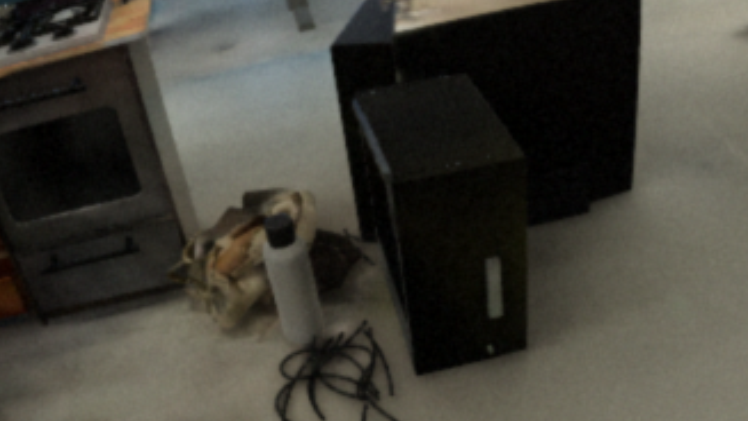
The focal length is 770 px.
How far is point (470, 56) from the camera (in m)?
1.349
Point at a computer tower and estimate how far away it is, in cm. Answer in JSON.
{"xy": [454, 280], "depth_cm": 118.7}
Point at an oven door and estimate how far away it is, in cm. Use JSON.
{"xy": [90, 149], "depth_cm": 136.6}
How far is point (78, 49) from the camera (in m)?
1.229
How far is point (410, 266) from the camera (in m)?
1.157
